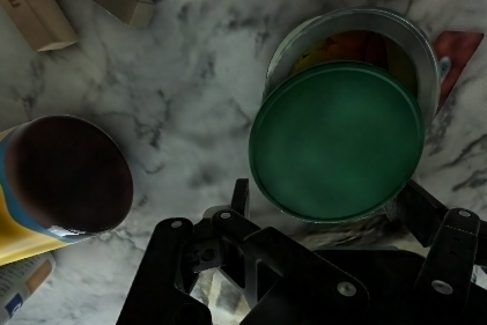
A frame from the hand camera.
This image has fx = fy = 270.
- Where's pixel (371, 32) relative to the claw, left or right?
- right
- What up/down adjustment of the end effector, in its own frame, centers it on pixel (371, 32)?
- up by 3.3 inches
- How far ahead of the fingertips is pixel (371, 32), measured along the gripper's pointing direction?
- 1.5 inches
